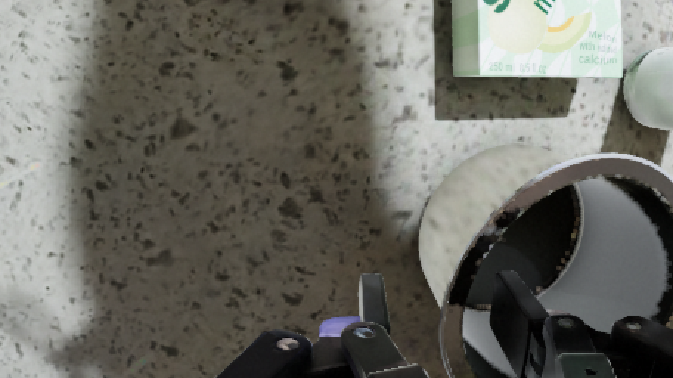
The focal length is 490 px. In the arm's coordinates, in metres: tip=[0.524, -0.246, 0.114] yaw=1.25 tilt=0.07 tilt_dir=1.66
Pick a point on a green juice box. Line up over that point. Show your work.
Green juice box: pixel (558, 9)
Going straight down, the gripper lands at: (405, 241)
Gap right in the image ≈ 0.051 m
Gap up in the image ≈ 0.104 m
Image right, in the arm's axes = (cos(yaw), sin(yaw)) = (cos(1.25), sin(1.25)) = (0.315, 0.949)
Image up, in the arm's axes = (-sin(yaw), cos(yaw)) = (-0.949, 0.315)
Move = gap right × image right + gap up × image up = 0.051 × (0.315, 0.949) + 0.104 × (-0.949, 0.315) = (-0.083, 0.081) m
Goal = tip + move = (0.524, -0.246) + (-0.083, 0.081) = (0.441, -0.165) m
Length of the move = √((-0.083)² + 0.081²) = 0.116 m
Lined up before the move (within 0.02 m)? 0.116 ≥ 0.02, so no
